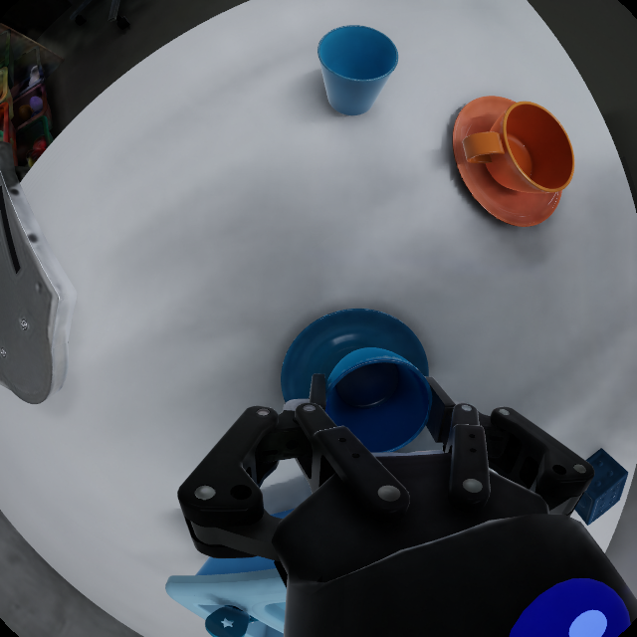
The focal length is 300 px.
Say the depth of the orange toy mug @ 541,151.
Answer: 144 mm
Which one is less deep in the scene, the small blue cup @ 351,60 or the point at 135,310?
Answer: the small blue cup @ 351,60
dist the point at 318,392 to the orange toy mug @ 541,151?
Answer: 215 mm
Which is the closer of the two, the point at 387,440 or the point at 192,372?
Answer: the point at 387,440
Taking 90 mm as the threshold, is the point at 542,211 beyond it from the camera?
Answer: yes
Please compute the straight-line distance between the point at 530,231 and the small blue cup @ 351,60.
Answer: 168 mm
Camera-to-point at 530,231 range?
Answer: 175 mm
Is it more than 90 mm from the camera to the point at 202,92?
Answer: yes
